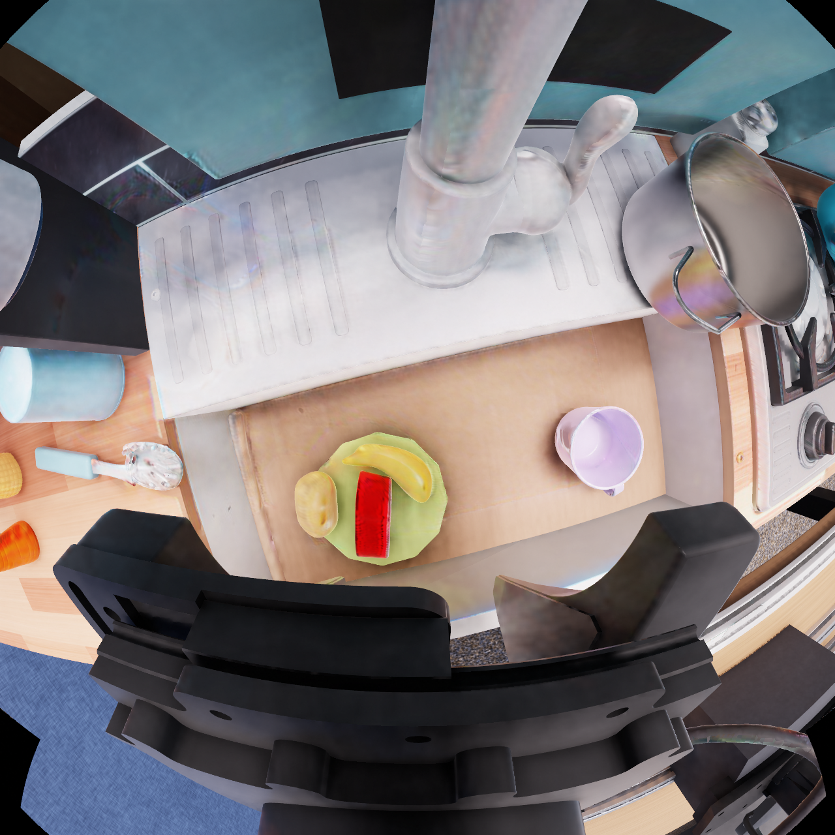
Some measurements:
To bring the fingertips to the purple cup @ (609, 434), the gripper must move one hundred thirty-eight millimetres to the right, ten millimetres up and one hundred nineteen millimetres forward.
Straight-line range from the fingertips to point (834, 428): two hundred ninety-five millimetres.
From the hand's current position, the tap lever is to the right.
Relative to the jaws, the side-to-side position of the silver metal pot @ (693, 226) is one hundred six millimetres to the right.
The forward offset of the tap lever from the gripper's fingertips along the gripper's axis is thirty millimetres.
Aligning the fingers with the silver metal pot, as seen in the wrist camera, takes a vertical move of one hundred fifty millimetres up.
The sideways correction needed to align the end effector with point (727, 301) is one hundred twenty-seven millimetres to the right.
